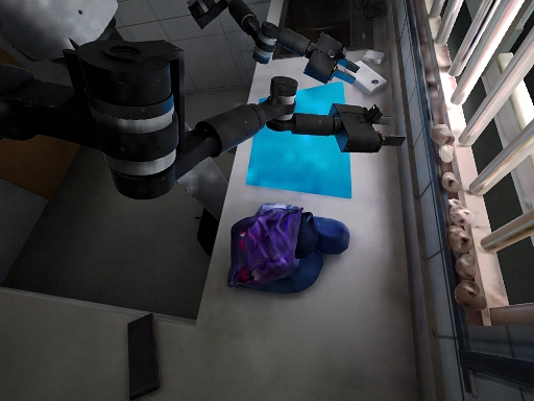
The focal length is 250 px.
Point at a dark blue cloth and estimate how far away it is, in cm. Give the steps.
Position in the image: (339, 237)
Edge pixels: (331, 218), (331, 254)
Span in the image = 254 - 218 = 36 px
Actual span ≈ 9.2 cm
Distance = focal length × actual span / span in the image = 250 × 9.2 / 36 = 63.9 cm
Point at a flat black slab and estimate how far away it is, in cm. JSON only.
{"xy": [146, 364], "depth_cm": 63.3}
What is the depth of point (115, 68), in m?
0.208
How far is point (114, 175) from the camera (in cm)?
29.5
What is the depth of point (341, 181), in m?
0.744
